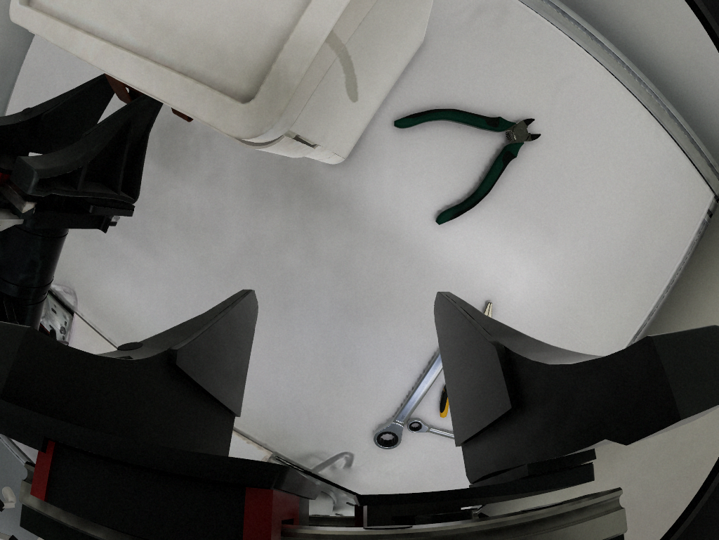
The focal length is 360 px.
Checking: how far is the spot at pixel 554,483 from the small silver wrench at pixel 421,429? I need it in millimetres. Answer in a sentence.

As the crow flies, the spot at pixel 554,483 to the small silver wrench at pixel 421,429 is 430 millimeters.

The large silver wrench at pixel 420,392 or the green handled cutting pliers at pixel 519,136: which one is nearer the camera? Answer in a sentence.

From the camera's viewpoint, the closer of the large silver wrench at pixel 420,392 and the green handled cutting pliers at pixel 519,136 is the green handled cutting pliers.

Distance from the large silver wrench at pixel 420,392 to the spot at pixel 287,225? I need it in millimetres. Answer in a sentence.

From the spot at pixel 287,225 to the large silver wrench at pixel 420,392 it is 267 millimeters.

